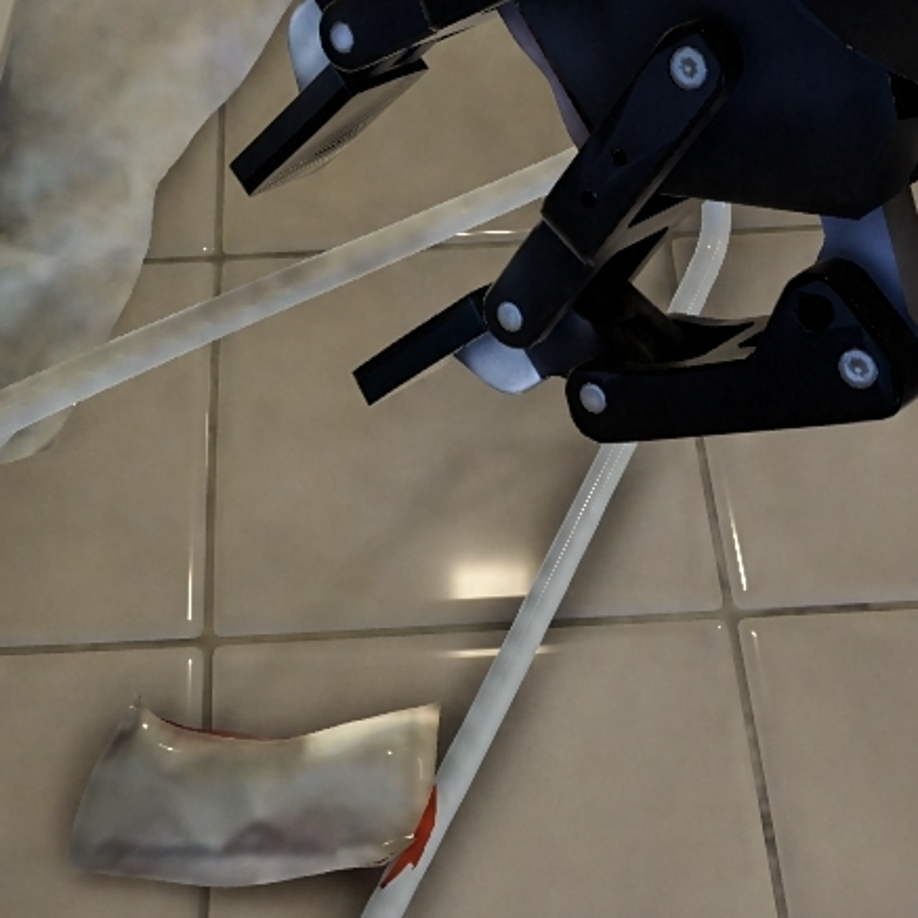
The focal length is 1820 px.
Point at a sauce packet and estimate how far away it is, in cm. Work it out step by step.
Position in the image: (345, 786)
Opposite edges: (86, 787), (436, 797)
Apparent span = √((436 − 86)² + (797 − 787)²) = 350 px
Real span ≈ 7.0 cm
Depth = focal length × real span ÷ apparent span = 1820 × 7.0 ÷ 350 = 36.4 cm
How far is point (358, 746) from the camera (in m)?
0.361
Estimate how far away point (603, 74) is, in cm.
26.8
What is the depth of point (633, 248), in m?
0.301
